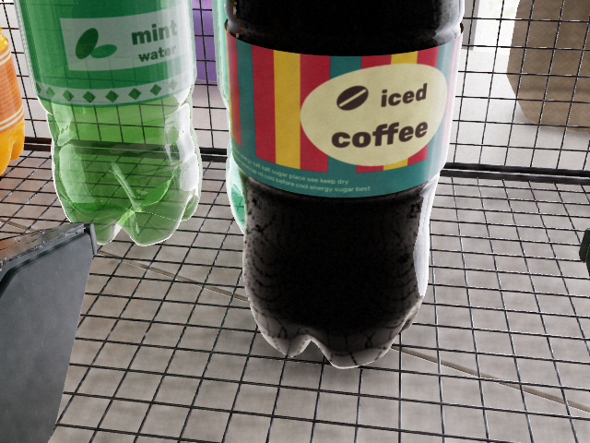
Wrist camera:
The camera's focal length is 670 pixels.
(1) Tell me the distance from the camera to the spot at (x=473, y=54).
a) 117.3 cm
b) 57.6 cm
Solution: b
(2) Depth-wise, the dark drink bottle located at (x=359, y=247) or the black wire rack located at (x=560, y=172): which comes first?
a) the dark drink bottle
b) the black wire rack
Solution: a
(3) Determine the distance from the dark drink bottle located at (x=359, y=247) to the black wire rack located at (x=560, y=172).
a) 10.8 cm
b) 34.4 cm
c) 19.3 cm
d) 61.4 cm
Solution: c
